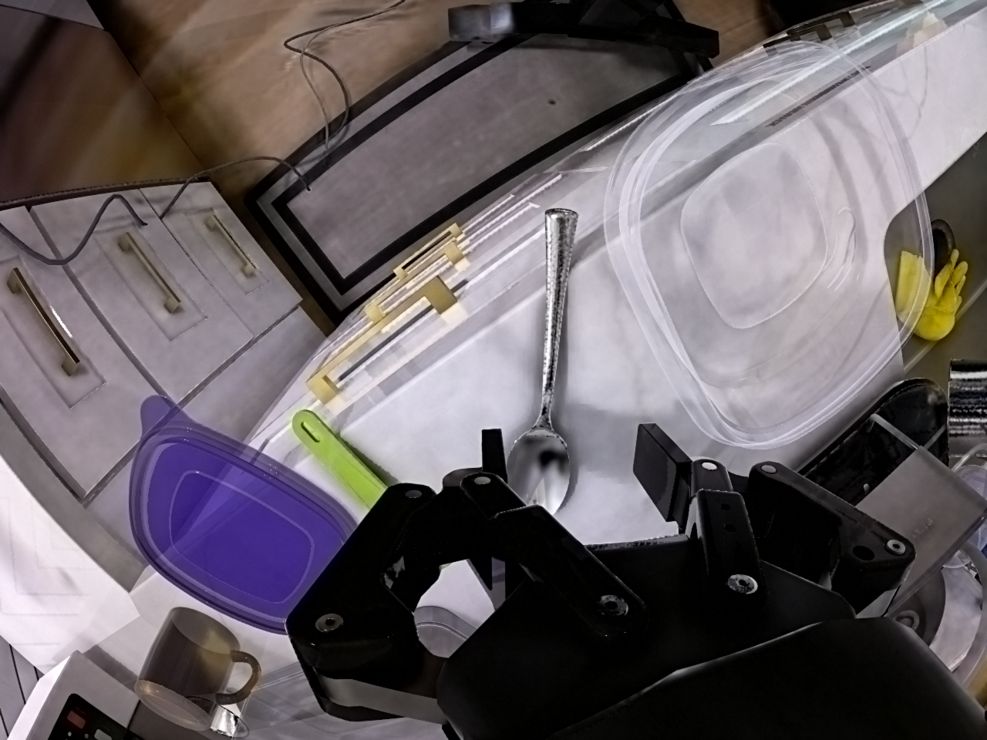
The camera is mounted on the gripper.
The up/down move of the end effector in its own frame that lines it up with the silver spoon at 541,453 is 32 mm down.
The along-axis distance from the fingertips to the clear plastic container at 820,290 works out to 49 mm.
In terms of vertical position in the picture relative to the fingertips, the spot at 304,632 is further down.
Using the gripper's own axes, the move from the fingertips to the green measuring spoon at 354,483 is 100 mm to the left, 47 mm down and 56 mm forward.
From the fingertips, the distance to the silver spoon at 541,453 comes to 69 mm.
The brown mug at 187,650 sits 342 mm from the gripper's fingertips.
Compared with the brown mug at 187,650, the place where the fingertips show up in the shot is higher.
